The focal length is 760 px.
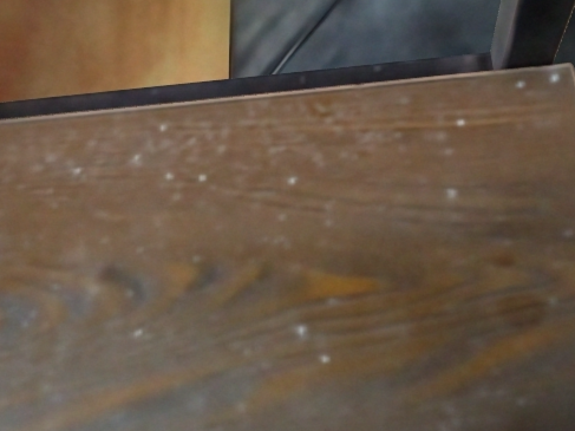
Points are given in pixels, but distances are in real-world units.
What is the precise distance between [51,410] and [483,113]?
0.227 meters

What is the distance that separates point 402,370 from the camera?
0.309m

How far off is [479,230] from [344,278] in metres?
0.063

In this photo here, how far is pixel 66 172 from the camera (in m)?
0.365

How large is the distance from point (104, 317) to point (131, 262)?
2.6 centimetres

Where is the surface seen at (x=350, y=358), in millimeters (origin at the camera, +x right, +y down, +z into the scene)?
(26, 60, 314)

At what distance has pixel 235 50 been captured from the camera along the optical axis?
854 mm

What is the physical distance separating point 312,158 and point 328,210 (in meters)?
0.027

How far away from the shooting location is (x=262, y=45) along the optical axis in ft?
2.746

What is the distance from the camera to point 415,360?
1.014ft

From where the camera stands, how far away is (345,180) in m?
0.343

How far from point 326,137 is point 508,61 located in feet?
0.306

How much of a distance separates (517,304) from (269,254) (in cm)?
11.0

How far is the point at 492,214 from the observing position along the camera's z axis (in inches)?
12.84

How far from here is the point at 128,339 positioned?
332mm

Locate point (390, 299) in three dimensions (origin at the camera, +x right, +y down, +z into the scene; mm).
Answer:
(44, 36, 320)

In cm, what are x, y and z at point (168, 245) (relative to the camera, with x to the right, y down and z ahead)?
(-5.2, 1.3, 34.5)

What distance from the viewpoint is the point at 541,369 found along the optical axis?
0.982ft
